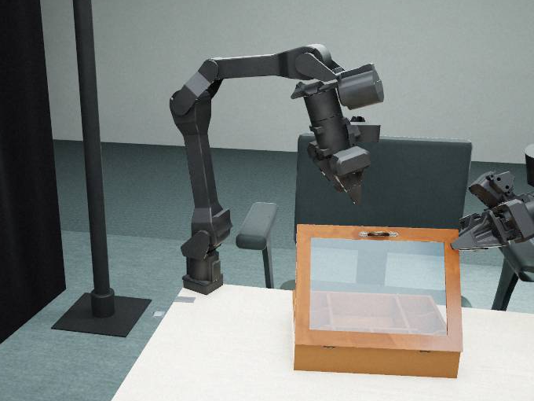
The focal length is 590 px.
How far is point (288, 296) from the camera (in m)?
1.220
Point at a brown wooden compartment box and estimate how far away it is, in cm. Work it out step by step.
Location: (392, 291)
Edges: (292, 298), (460, 303)
Span in the image = sqrt((460 - 292)**2 + (303 - 298)**2) = 168 px
True span ~ 26.6 cm
Depth = focal length * true span / span in the image = 590 * 26.6 / 168 = 93.4 cm
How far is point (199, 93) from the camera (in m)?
1.086
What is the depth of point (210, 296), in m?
1.214
